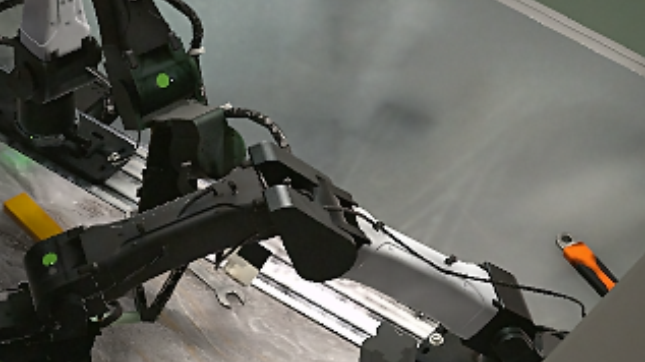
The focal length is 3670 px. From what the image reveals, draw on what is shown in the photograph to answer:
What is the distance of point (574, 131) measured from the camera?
4.088 m

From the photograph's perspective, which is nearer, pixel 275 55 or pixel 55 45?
pixel 55 45

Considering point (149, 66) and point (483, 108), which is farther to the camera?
point (483, 108)

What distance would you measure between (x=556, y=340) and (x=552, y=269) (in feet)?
0.333

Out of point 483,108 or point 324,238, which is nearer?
point 324,238

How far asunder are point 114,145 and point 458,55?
423 mm

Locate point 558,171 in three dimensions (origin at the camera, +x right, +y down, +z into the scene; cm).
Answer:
(26.0, -1.0, 404.0)

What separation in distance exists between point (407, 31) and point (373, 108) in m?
0.137

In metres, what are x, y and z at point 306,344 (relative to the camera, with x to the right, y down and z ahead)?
(-0.017, 0.171, 3.835)

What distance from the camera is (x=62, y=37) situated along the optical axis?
388.5cm

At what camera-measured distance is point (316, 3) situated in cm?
421.0

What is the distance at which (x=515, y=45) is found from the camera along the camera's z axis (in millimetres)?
4182

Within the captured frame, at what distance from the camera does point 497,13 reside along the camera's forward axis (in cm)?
422.0

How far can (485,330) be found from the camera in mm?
3685

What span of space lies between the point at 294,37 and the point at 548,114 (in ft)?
0.998

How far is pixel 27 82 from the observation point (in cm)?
392.2

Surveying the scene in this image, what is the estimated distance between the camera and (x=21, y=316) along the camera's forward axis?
3.537m
